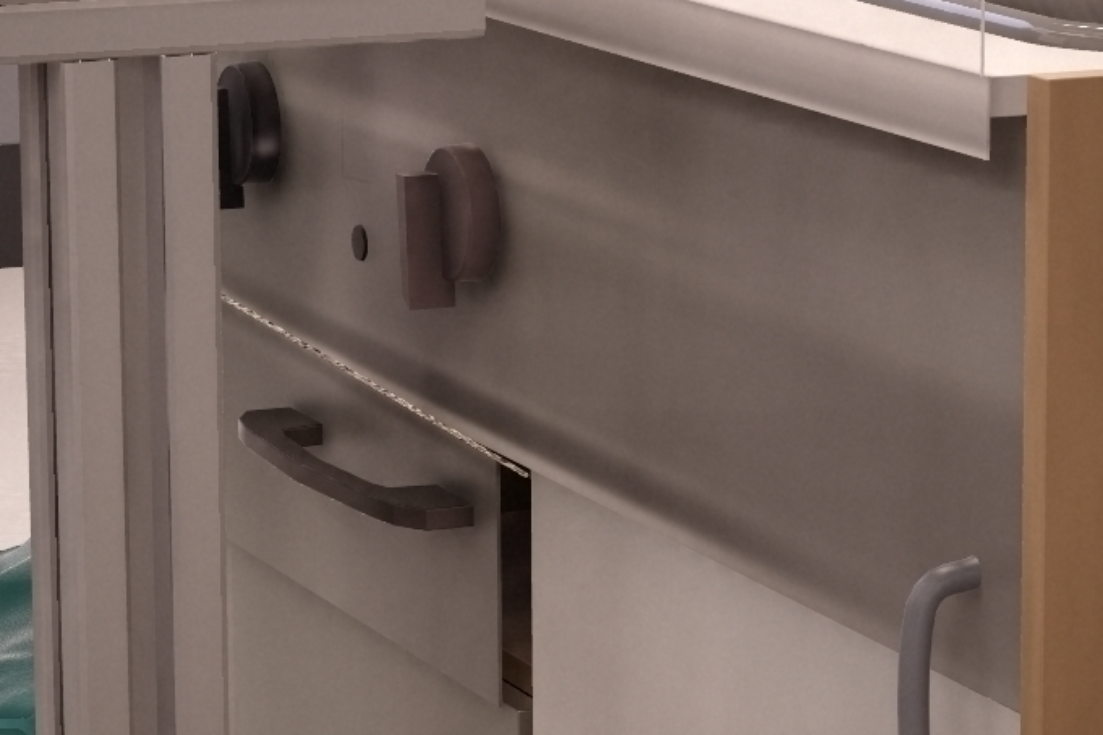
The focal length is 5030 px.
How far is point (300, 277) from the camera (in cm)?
167.0
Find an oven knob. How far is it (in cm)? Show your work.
Location: (431, 250)
Edge pixels: (445, 145), (454, 305)
Size in the image = sqrt((454 - 445)^2 + (305 - 145)^2) = 160 px
Physical size ≈ 5.0 cm
Depth = focal length * physical size / size in the image = 5030 * 5.0 / 160 = 157.2 cm
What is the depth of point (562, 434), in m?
1.469
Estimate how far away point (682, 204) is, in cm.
137.7
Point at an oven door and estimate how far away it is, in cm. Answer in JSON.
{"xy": [305, 444], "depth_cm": 165.4}
